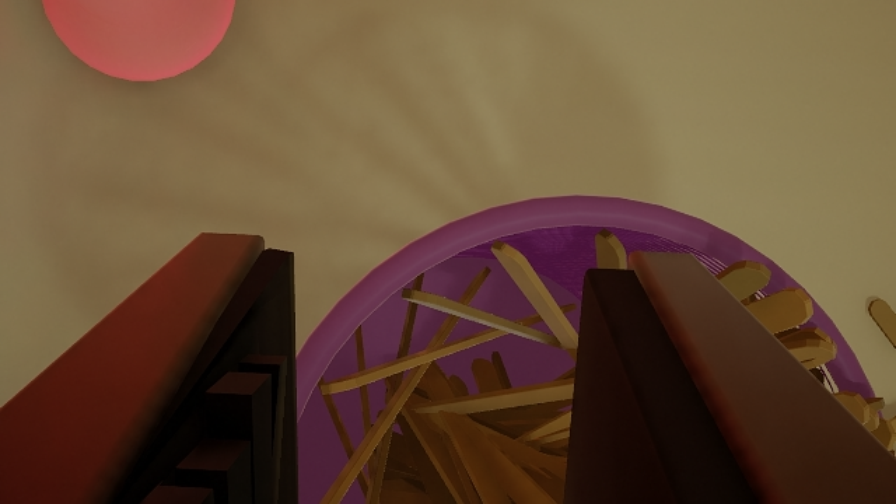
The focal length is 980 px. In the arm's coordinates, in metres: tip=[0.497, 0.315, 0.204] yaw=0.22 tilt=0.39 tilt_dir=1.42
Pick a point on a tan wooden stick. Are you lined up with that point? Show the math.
Tan wooden stick: at (882, 321)
Spot straight below the gripper: (338, 335)
Gap right in the image ≈ 0.131 m
Gap up in the image ≈ 0.009 m
Image right, in the arm's axes = (cos(yaw), sin(yaw)) = (cos(0.22), sin(0.22)) = (0.976, 0.218)
Image up, in the arm's axes = (-sin(yaw), cos(yaw)) = (-0.218, 0.976)
Move = gap right × image right + gap up × image up = 0.131 × (0.976, 0.218) + 0.009 × (-0.218, 0.976) = (0.126, 0.037) m
Target = tip + move = (0.497, 0.315) + (0.126, 0.037) = (0.623, 0.352) m
Distance to move = √(0.126² + 0.037²) = 0.131 m
Lined up (within 0.02 m)? 0.131 ≥ 0.02, so no
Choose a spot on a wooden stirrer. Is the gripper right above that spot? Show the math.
Wooden stirrer: at (543, 338)
Spot straight below the gripper: (338, 335)
Gap right in the image ≈ 0.033 m
Gap up in the image ≈ 0.003 m
Image right, in the arm's axes = (cos(yaw), sin(yaw)) = (cos(0.22), sin(0.22)) = (0.976, 0.218)
Image up, in the arm's axes = (-sin(yaw), cos(yaw)) = (-0.218, 0.976)
Move = gap right × image right + gap up × image up = 0.033 × (0.976, 0.218) + 0.003 × (-0.218, 0.976) = (0.032, 0.010) m
Target = tip + move = (0.497, 0.315) + (0.032, 0.010) = (0.529, 0.325) m
Distance to move = √(0.032² + 0.010²) = 0.034 m
Lined up (within 0.02 m)? 0.034 ≥ 0.02, so no
